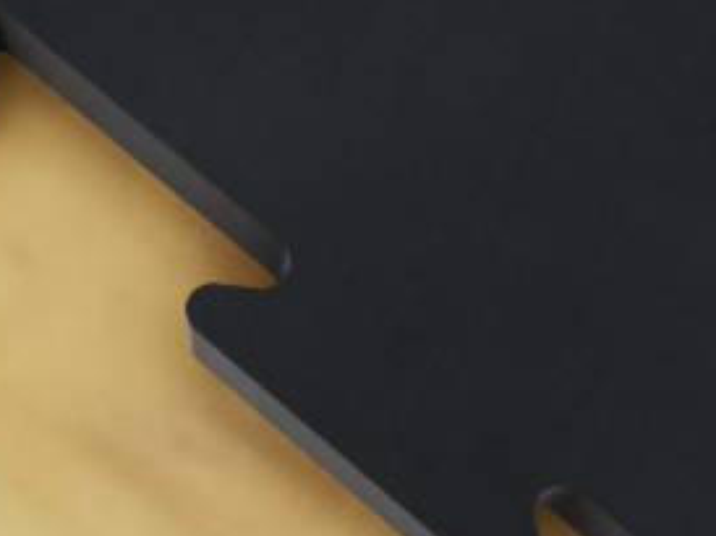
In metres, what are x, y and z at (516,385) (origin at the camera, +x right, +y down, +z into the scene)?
(0.024, 0.018, 0.186)

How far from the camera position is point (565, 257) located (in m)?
0.193

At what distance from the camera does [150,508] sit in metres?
0.198

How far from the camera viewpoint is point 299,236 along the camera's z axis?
0.623 ft

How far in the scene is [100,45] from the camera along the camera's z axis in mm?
197

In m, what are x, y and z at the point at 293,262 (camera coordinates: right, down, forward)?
(-0.010, -0.001, 0.188)

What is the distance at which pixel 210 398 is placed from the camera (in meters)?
0.205

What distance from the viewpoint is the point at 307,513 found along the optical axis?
0.654ft

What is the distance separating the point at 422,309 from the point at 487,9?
0.053 meters

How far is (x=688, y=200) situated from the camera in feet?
0.653

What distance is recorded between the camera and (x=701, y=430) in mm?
186

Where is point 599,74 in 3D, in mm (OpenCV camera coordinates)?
(39, -31, 205)

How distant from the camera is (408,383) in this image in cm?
18.4

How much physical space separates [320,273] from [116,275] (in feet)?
0.142

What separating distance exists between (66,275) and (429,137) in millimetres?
67
